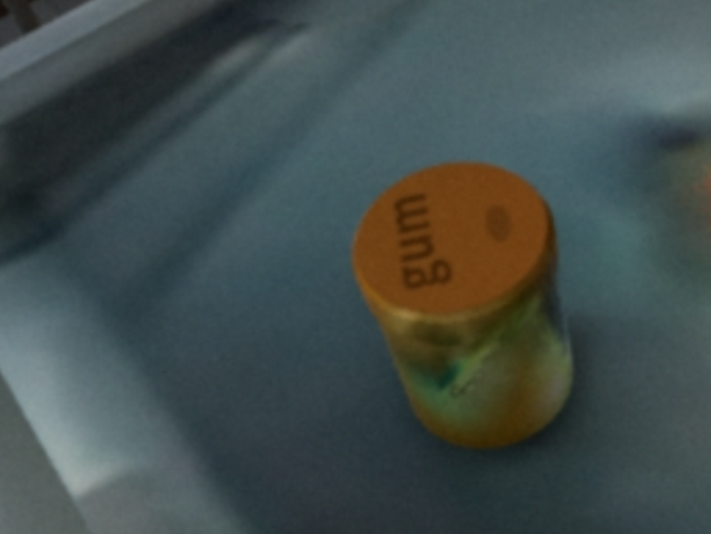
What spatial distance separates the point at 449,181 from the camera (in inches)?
15.86

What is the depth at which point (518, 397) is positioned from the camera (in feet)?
1.34

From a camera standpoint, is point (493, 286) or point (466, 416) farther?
point (466, 416)

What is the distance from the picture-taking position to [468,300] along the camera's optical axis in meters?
0.37

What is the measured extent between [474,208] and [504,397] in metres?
0.07

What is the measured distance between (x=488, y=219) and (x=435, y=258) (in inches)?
0.85

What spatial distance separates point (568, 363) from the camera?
0.43 metres

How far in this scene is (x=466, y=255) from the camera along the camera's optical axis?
0.38 meters

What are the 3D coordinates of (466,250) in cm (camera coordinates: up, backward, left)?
(0.5, -38.3, -3.5)

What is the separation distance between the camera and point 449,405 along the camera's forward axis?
1.356 feet

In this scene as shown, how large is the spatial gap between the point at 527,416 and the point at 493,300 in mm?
69

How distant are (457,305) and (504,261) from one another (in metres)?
0.02

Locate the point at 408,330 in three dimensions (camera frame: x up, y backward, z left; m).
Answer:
(-0.020, -0.381, -0.016)

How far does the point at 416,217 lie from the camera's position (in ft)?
1.30

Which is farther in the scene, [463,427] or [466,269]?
[463,427]

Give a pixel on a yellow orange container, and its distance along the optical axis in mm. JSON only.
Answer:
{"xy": [493, 402], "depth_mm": 408}

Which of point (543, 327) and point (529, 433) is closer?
point (543, 327)

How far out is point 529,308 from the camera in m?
0.38
